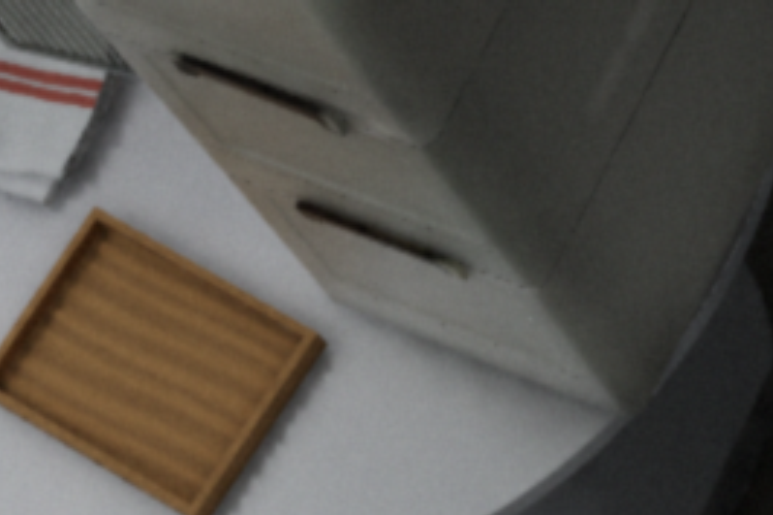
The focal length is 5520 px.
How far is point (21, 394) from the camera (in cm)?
453.6
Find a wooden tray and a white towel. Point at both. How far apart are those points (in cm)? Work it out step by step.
Wooden tray: pixel (245, 434), depth ≈ 442.6 cm
White towel: pixel (47, 193), depth ≈ 457.7 cm
Gap in the image plane ≈ 25.8 cm
Depth gap = 457.7 - 442.6 = 15.1 cm
Distance = sqrt(gap in the image plane^2 + depth gap^2) = sqrt(25.8^2 + 15.1^2) = 29.9 cm
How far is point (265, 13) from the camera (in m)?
3.743
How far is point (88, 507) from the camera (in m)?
4.486
